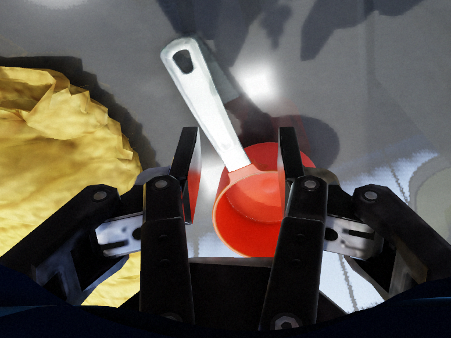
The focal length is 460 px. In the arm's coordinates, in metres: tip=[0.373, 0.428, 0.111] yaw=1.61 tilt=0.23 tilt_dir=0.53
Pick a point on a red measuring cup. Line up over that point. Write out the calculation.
Red measuring cup: pixel (243, 225)
Spot straight below the gripper: (230, 77)
Offset right in the image ~ 0.003 m
Offset up in the image ~ -0.095 m
Image right, in the arm's axes = (cos(yaw), sin(yaw)) = (cos(1.61), sin(1.61)) = (-0.039, 0.999)
Image up, in the arm's axes = (-sin(yaw), cos(yaw)) = (-0.999, -0.039)
Move = offset right * image right + offset up * image up = 0.003 * (-0.039, 0.999) + (-0.095) * (-0.999, -0.039) = (0.095, 0.007) m
New position = tip + move = (0.373, 0.428) + (0.095, 0.007) = (0.468, 0.435) m
Length of the move = sqrt(0.095**2 + 0.007**2) = 0.095 m
Lined up before the move (within 0.02 m)? 0.095 >= 0.02, so no
